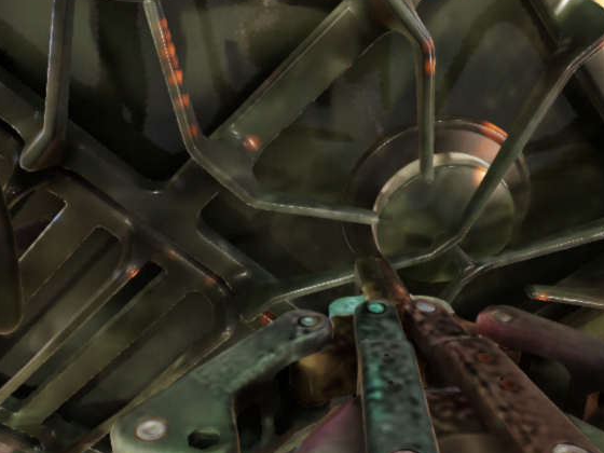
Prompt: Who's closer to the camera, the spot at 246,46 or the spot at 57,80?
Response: The spot at 57,80, by the look of it.

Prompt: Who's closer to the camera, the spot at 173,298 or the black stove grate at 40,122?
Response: The black stove grate at 40,122, by the look of it.

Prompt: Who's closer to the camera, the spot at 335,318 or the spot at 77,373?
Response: The spot at 335,318, by the look of it.

